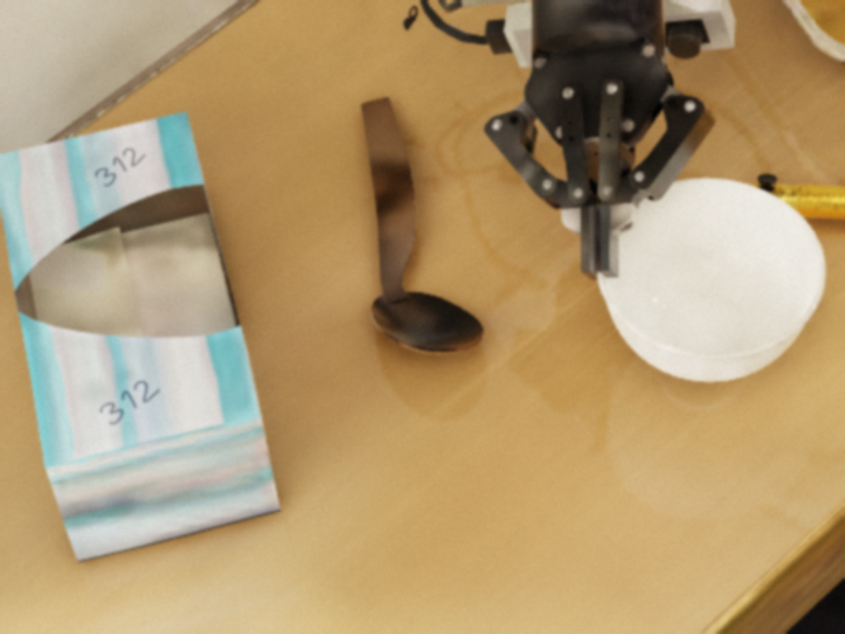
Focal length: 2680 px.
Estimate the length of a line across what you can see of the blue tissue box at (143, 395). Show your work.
Physical span ≈ 24.4 cm
Opposite edges: (83, 135), (176, 537)
Apparent span = sqrt((176 - 83)^2 + (537 - 135)^2) = 413 px
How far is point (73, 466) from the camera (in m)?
1.425
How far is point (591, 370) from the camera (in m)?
1.546
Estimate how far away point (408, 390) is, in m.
1.548
